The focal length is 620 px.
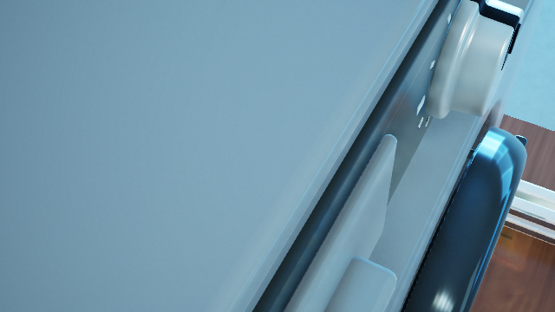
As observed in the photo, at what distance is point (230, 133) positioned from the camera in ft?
0.442

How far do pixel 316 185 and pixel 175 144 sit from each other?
0.031 meters

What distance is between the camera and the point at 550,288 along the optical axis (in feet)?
2.041

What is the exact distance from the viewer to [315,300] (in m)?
0.148

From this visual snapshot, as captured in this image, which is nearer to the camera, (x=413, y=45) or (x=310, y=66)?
(x=310, y=66)

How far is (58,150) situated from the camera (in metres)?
0.134

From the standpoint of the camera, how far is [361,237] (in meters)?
0.173

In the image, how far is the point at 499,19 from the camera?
0.665 feet

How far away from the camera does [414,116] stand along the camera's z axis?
20.6cm

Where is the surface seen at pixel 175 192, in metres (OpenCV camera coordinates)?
(-0.021, 0.007, 0.126)

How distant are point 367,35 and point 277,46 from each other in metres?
0.022

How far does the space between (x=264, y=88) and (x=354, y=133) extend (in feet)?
0.088

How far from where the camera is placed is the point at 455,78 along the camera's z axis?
20.7cm

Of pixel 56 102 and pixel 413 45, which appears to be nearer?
pixel 56 102

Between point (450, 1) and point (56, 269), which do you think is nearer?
point (56, 269)

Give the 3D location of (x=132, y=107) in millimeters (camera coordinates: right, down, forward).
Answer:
(-33, -11, 141)

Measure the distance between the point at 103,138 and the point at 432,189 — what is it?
0.145m

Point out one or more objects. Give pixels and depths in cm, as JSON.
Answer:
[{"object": "washing machine door", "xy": [444, 268], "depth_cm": 27.2}, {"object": "washing machine dial", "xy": [460, 63], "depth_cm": 20.4}]
